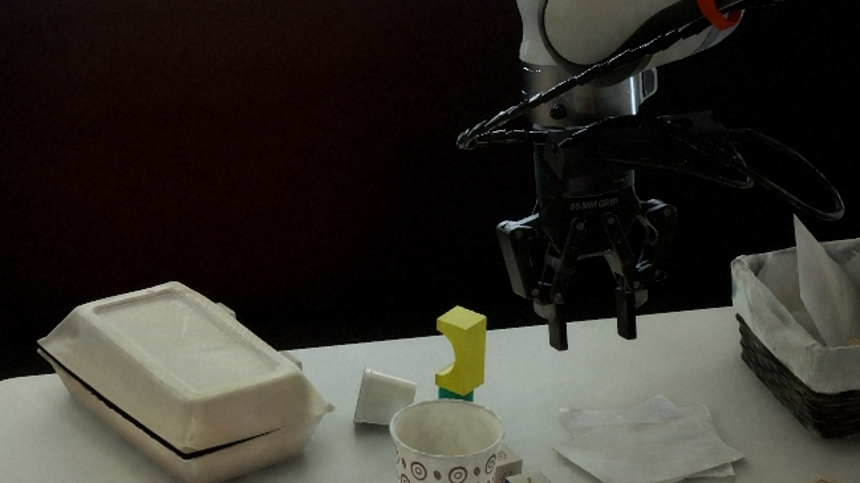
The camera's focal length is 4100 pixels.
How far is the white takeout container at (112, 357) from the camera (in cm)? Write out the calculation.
Real span: about 21.9 cm
Opposite edges: (85, 304), (290, 457)
Span in pixels = sqrt((290 - 85)^2 + (457 - 304)^2) = 256 px
Distance from the camera = focal length * real span / span in pixels = 4100 * 21.9 / 256 = 350.7 cm
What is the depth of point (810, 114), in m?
4.041
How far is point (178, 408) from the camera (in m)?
3.231
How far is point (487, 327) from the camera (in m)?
4.020
